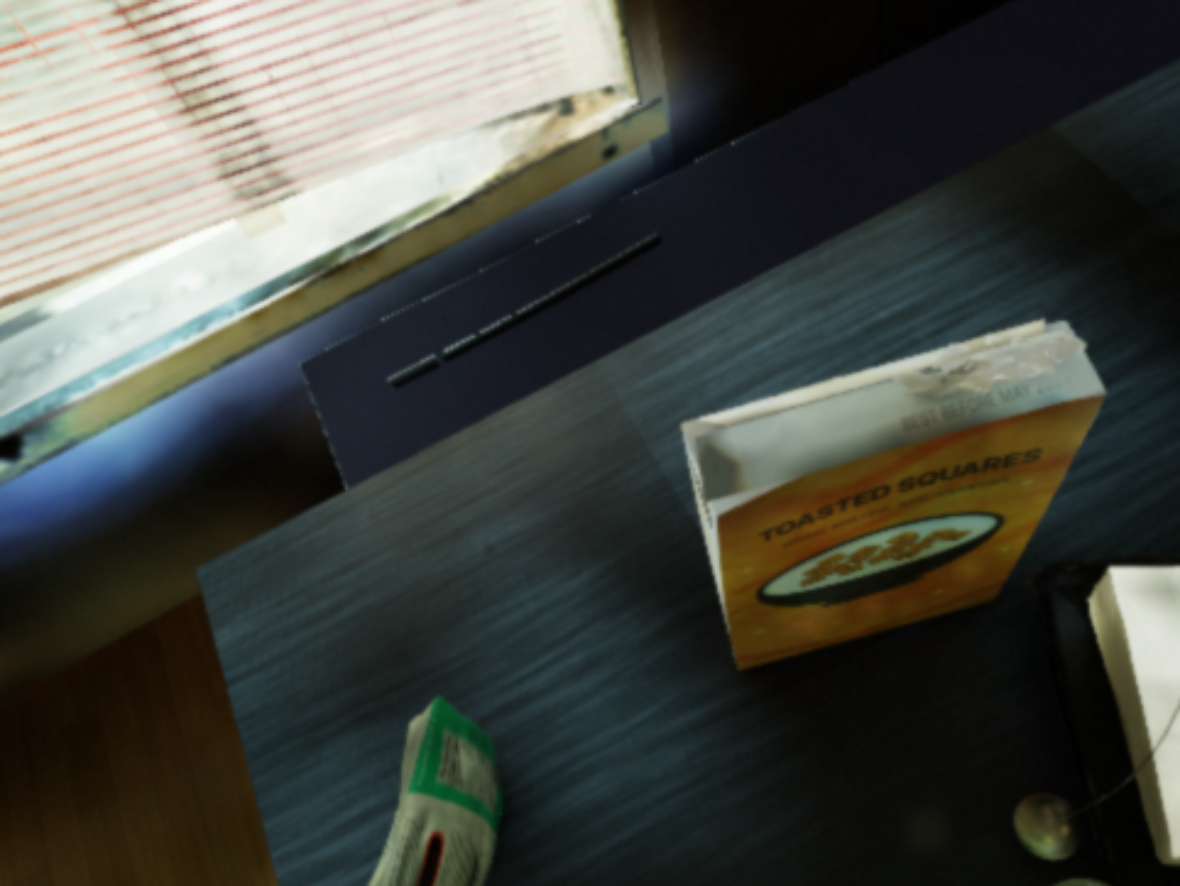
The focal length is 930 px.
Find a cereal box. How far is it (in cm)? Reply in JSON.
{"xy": [811, 539], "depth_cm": 50.4}
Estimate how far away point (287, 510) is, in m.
1.617
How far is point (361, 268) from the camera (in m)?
1.273
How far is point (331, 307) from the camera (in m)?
1.305
